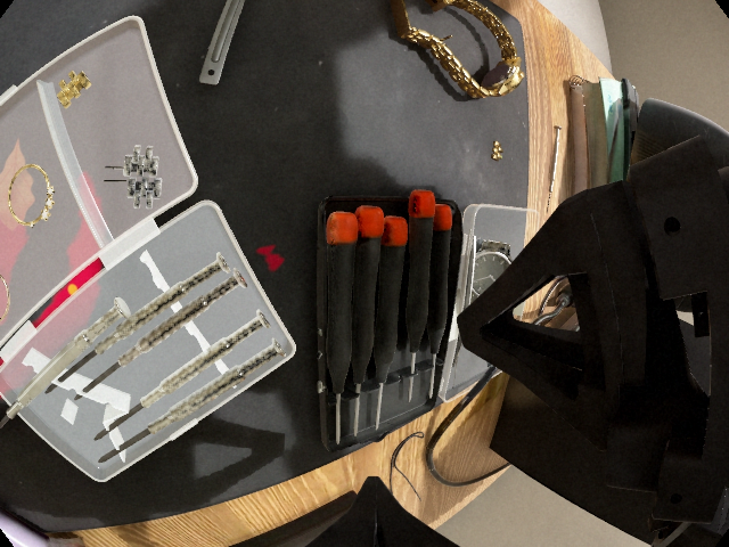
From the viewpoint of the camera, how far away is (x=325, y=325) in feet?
0.379

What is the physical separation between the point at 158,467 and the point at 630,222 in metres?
0.184

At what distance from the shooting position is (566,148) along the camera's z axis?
0.215 meters

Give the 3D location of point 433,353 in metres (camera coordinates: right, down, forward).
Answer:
(0.037, 0.043, 0.156)

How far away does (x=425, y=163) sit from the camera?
5.18 inches

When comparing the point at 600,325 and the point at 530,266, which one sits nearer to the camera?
the point at 600,325

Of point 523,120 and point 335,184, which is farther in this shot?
point 523,120

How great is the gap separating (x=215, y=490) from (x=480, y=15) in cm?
28.4

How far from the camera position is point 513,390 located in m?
0.250

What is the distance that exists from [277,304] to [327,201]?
0.043 m

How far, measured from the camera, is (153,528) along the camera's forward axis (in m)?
0.102

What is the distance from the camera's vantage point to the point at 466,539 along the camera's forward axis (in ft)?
1.011

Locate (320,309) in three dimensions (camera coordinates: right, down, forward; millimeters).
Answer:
(-17, 14, 117)

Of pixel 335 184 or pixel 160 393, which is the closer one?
pixel 160 393

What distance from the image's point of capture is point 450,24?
117 mm

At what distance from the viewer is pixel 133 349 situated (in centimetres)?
7.6
